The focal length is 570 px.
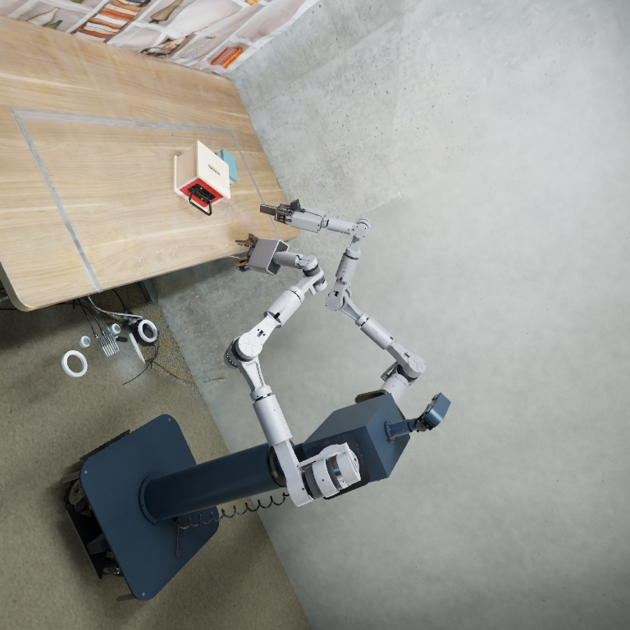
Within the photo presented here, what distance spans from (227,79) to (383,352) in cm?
135.4

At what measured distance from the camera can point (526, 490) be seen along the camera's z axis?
7.932 ft

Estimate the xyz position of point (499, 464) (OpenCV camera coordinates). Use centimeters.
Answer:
(78.8, 64.1, 243.4)

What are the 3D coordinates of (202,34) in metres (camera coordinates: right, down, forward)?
(-0.403, -1.000, 2.030)

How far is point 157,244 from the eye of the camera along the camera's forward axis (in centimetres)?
163.7

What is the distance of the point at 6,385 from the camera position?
203.4 cm

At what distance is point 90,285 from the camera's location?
136.7 cm

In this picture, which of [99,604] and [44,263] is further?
[99,604]

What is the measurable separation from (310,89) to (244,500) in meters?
1.99

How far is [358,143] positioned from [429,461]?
4.651ft

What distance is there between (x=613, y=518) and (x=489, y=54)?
1.89 metres

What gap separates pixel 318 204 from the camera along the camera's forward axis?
8.075 feet

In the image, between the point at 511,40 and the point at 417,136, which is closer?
the point at 511,40

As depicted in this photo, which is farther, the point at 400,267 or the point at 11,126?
the point at 400,267

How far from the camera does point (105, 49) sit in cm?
175.9

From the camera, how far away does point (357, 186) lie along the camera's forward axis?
2.38m

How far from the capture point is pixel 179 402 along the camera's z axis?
2758mm
